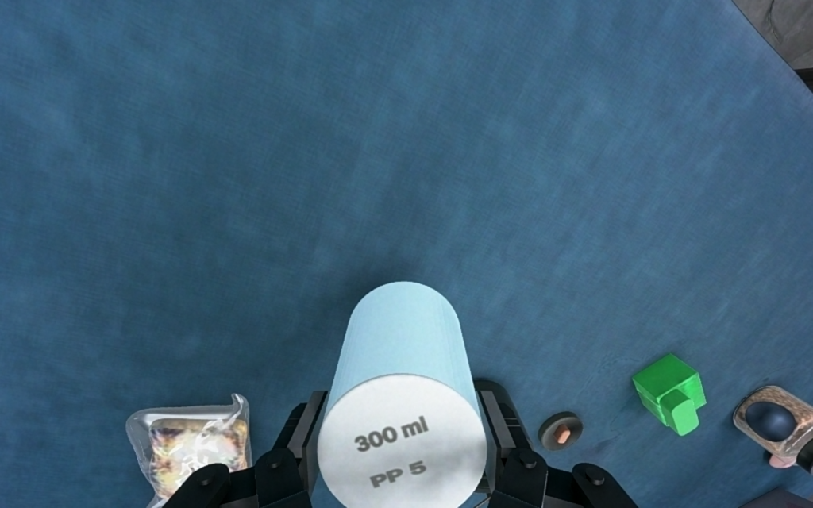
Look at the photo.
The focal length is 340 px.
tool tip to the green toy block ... 15.1in.
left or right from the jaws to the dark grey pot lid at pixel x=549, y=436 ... Right.
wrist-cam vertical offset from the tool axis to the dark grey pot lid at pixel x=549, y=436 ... Down by 8.0in.
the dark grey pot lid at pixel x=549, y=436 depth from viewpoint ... 16.6in.
